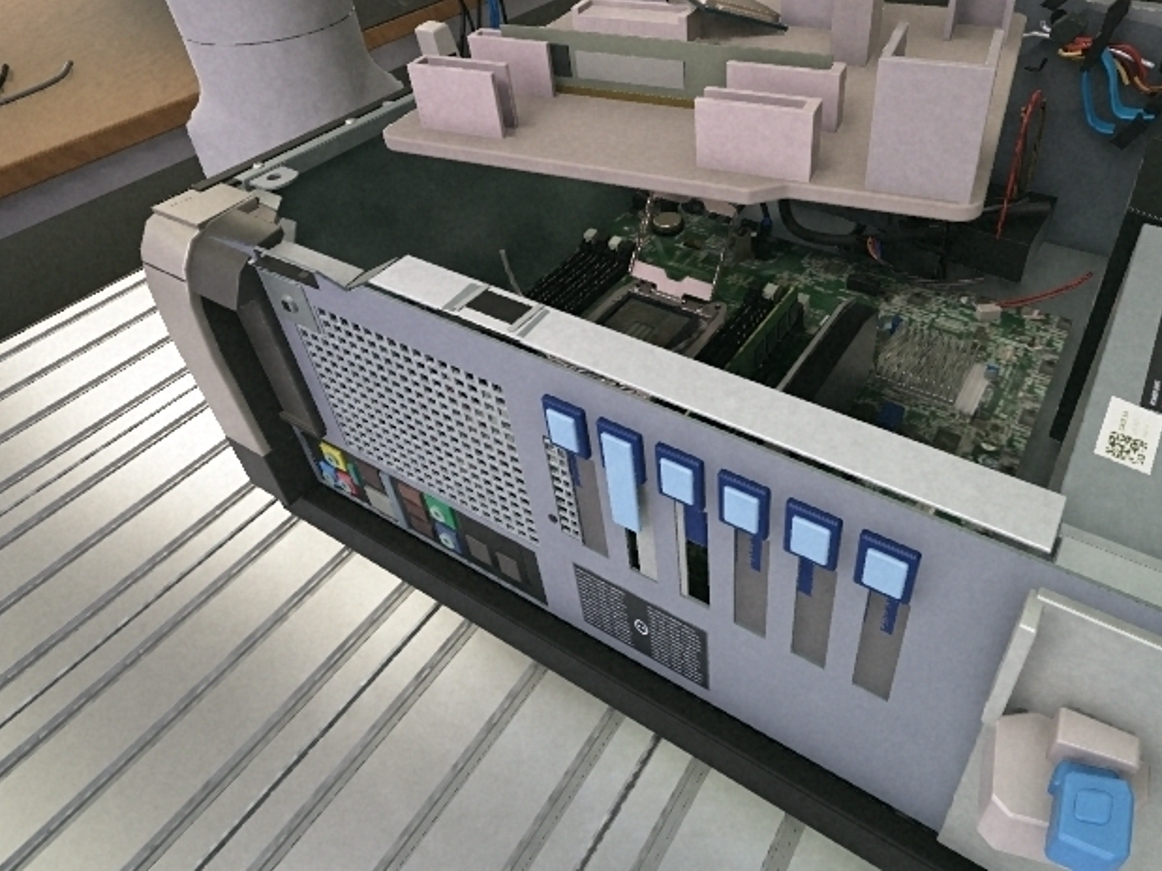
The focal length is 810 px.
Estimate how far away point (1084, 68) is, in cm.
46.9
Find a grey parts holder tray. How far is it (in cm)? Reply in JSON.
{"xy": [875, 124], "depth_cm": 24.2}
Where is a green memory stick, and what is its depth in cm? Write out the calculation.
Pixel: (590, 59)
Edges: (660, 104), (666, 39)
Apparent size = √((666 − 660)² + (104 − 39)²) = 65 px
Actual size ≈ 2.5 cm
Distance from the camera = focal length × actual size / apparent size = 810 × 2.5 / 65 = 31.2 cm
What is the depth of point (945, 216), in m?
0.249
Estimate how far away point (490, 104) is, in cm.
28.6
